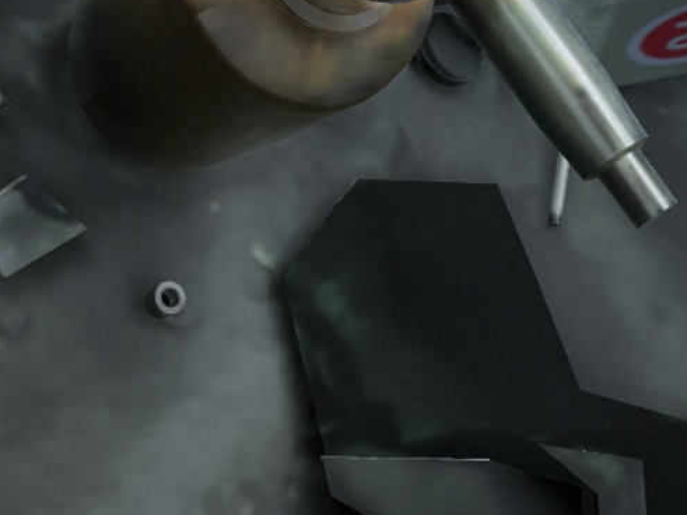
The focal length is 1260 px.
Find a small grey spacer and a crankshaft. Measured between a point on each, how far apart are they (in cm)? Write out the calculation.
Small grey spacer: pixel (176, 301), depth ≈ 32.3 cm
Crankshaft: pixel (516, 42), depth ≈ 30.0 cm
Difference across the image ≈ 10.2 cm
Depth difference = 32.3 − 30.0 = 2.3 cm
Distance = √(difference across the image² + depth difference²) = √(10.2² + 2.3²) = 10.5 cm
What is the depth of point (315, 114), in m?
0.25
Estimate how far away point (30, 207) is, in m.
0.31
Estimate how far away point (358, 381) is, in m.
0.34
